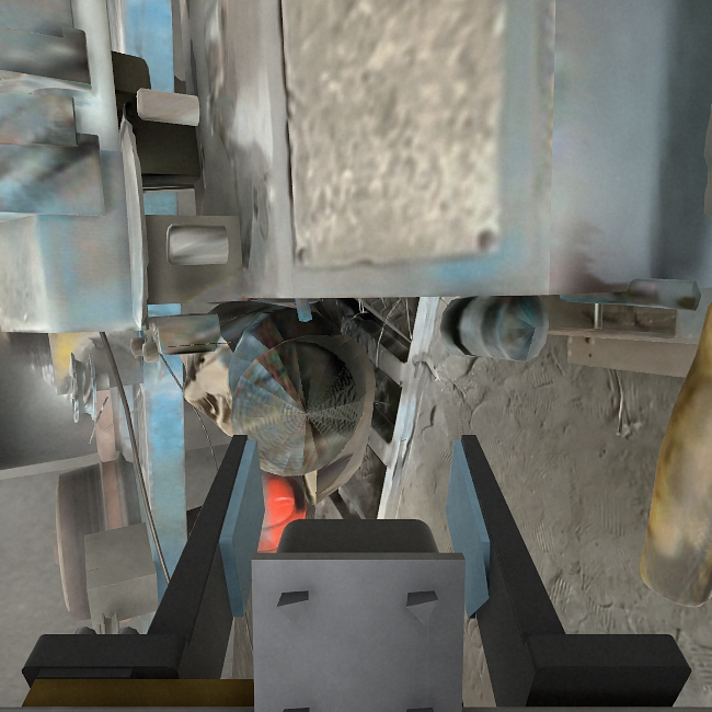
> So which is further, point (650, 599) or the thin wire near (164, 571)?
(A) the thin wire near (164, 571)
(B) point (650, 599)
(B)
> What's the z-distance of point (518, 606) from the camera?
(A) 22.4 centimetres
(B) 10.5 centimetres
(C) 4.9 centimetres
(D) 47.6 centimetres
(B)
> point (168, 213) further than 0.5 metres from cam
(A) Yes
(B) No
(A)
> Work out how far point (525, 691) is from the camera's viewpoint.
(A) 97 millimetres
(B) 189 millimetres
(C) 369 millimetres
(A)
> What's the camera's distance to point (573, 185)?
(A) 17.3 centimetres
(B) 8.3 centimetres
(A)
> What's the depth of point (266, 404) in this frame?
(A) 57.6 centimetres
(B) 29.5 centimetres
(B)
